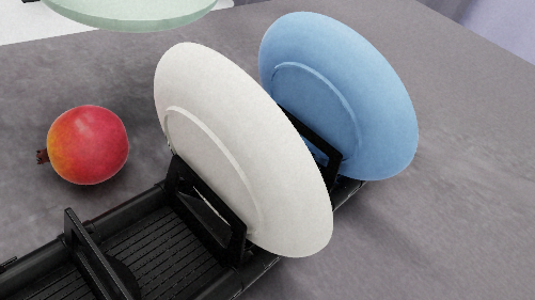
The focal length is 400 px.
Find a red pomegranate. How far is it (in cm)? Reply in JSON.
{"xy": [104, 145], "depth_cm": 37.0}
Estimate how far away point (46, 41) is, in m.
0.581
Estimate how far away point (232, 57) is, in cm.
65.5
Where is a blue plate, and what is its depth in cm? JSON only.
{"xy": [320, 88], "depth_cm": 37.2}
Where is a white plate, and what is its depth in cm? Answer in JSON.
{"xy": [232, 154], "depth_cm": 26.4}
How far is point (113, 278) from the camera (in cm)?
26.1
